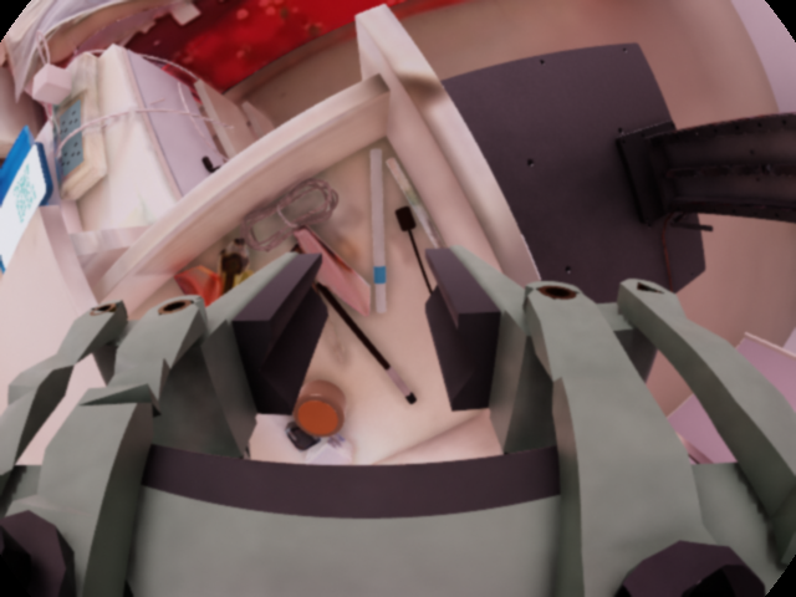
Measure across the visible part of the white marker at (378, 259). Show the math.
True span ≈ 8.6 cm
Edge pixels: (376, 197), (381, 313)
Span in the image = sqrt((381 - 376)^2 + (313 - 197)^2) = 116 px
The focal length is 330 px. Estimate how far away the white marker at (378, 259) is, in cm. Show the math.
Distance from the camera = focal length * true span / span in the image = 330 * 8.6 / 116 = 24.5 cm
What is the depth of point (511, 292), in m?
0.06
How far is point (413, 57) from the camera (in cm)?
11.4
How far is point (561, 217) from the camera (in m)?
0.47
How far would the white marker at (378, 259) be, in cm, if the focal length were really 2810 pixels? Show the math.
Distance from the camera = focal length * true span / span in the image = 2810 * 8.6 / 116 = 208.3 cm
